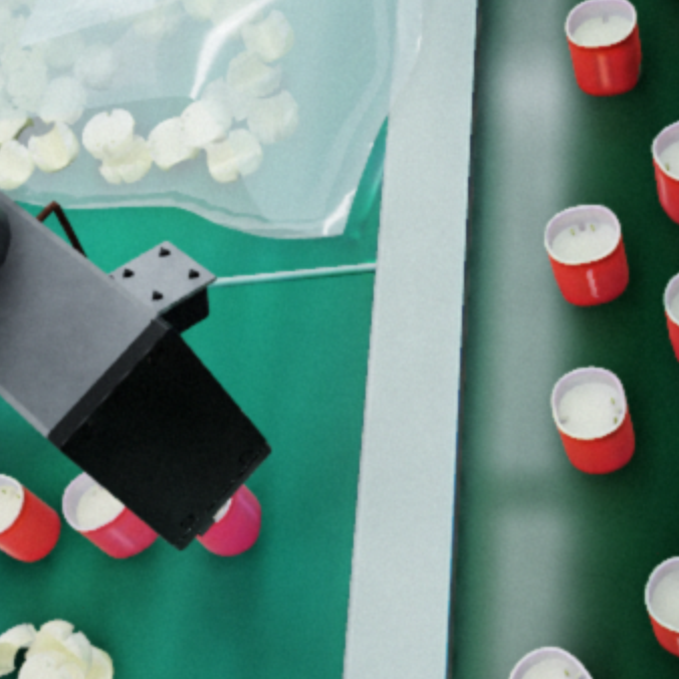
Compute the real length of the red case seen at 601,430.
[A] 2.1 cm
[B] 4.4 cm
[B]
The red case seen at 601,430 — how wide is it in reality?
2.6 cm.
between the belt rail seen at 404,513 and the white inserts seen at 65,147 which is further from camera
[A] the belt rail
[B] the white inserts
[B]
